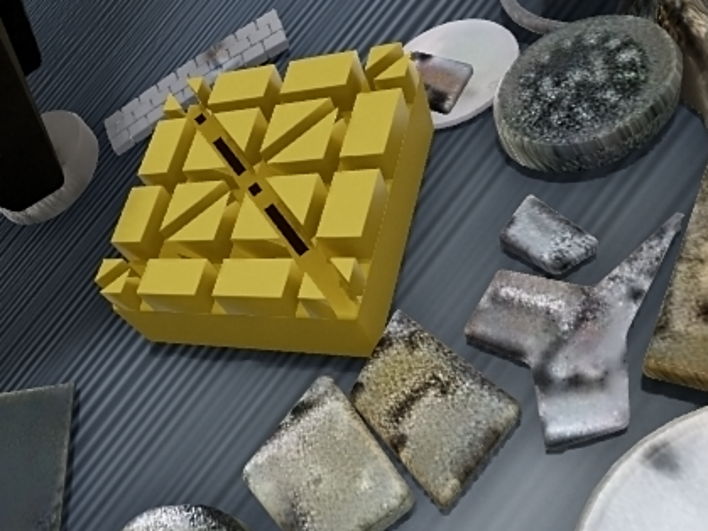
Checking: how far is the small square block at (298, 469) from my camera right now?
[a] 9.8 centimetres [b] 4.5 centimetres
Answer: [a]
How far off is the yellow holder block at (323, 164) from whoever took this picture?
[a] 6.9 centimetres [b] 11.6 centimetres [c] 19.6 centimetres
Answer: [b]
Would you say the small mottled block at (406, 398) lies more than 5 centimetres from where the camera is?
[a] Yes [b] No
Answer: [a]
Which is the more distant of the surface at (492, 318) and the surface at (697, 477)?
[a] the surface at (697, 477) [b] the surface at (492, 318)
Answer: [b]
